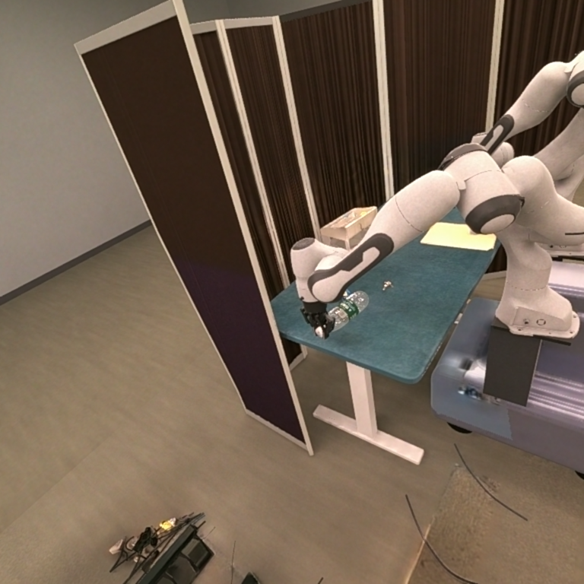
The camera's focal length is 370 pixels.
From the viewpoint of this photo, the clear plastic bottle at (351, 311) is 4.1 feet away.
Point (351, 23) lies at roughly 6.0 feet from the camera.
The image puts point (369, 45) at a depth of 6.1 feet.
The clear plastic bottle at (351, 311) lies at a distance from point (166, 44) of about 3.0 feet.
Point (492, 340) appears at a camera distance of 4.0 feet.
